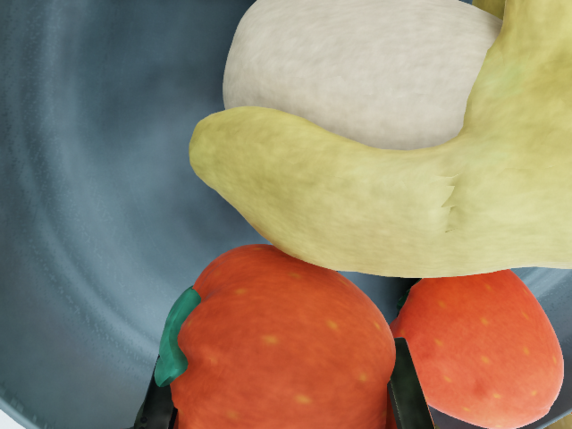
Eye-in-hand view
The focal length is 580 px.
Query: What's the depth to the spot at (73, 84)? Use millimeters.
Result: ~132 mm
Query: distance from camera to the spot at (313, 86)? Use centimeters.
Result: ~10.0 cm
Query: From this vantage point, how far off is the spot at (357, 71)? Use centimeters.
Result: ~9.6 cm
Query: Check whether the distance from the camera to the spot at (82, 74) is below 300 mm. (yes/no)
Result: yes
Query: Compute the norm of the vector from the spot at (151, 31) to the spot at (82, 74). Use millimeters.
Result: ~18 mm
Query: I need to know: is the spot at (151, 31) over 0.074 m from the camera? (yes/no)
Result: yes
